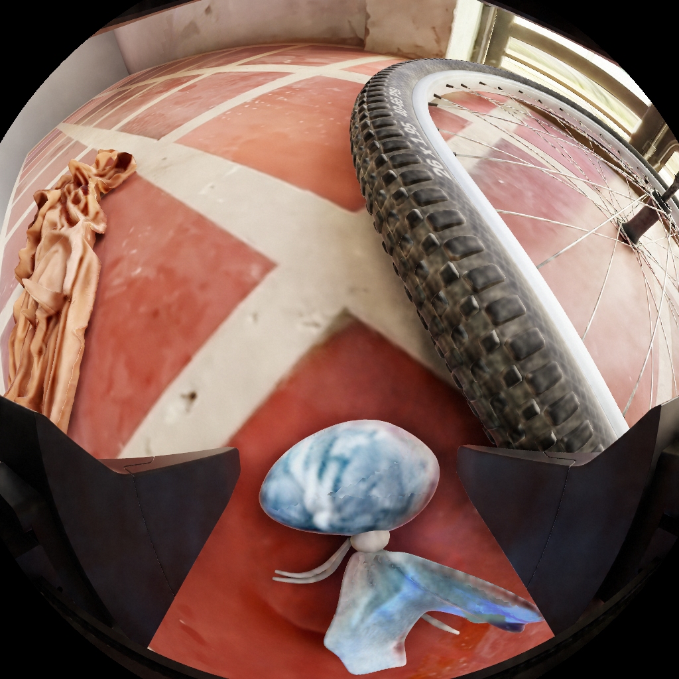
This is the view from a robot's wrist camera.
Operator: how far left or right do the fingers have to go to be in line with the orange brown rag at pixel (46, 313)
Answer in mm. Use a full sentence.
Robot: The side-to-side move that centers the gripper on the orange brown rag at pixel (46, 313) is 204 mm to the left.
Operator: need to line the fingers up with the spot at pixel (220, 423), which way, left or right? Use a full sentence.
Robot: To bring the tool in line with the spot at pixel (220, 423), nudge it left.
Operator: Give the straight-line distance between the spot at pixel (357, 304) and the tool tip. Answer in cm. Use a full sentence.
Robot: From the fingertips, the distance to the spot at pixel (357, 304) comes to 7.5 cm.
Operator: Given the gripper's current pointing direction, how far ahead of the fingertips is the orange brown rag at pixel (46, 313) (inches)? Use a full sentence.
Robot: Ignoring sideways offset, the orange brown rag at pixel (46, 313) is ahead of the fingertips along the gripper's axis by 0.6 in.
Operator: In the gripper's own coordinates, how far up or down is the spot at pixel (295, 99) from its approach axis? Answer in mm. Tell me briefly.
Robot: You'd move 332 mm up.
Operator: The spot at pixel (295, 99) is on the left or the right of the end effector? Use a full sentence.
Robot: The side of the gripper that the spot at pixel (295, 99) is on is the left.
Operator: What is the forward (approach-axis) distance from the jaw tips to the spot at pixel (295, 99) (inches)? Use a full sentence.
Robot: Along the tool axis, the spot at pixel (295, 99) sits beyond the tool tip by 4.8 in.
